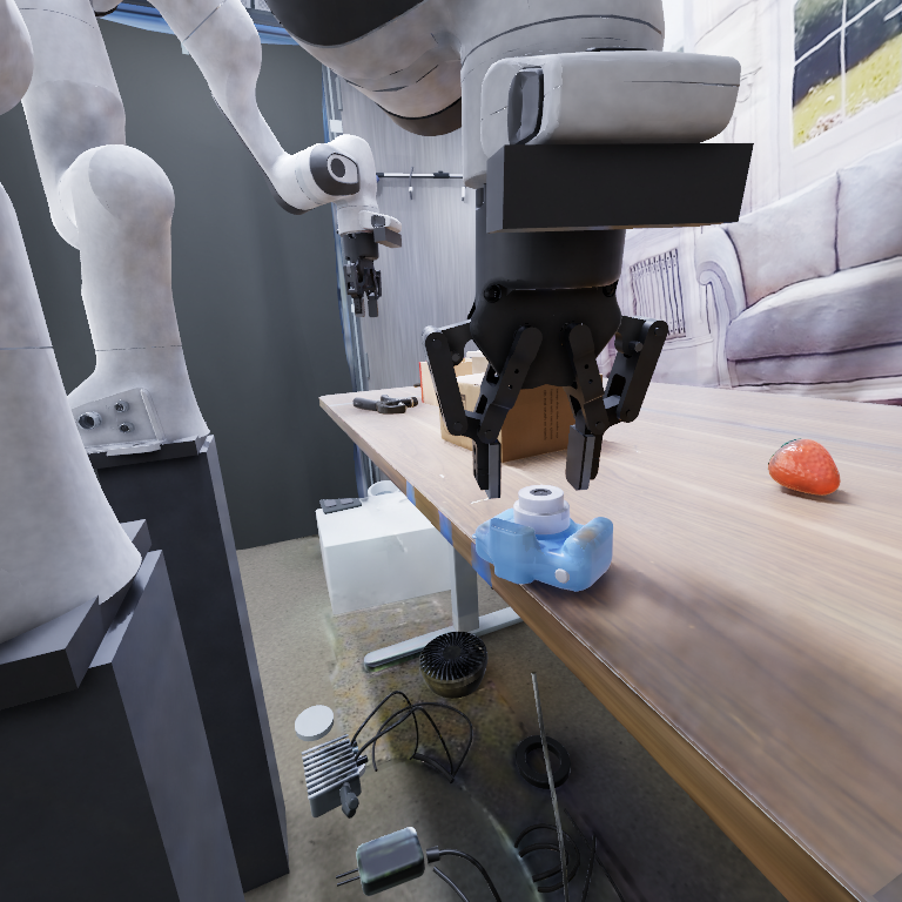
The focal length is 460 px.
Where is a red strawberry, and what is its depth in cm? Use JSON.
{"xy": [796, 473], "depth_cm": 36.8}
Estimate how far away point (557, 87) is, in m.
0.141
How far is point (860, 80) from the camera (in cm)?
64.6
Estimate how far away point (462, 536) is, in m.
0.355
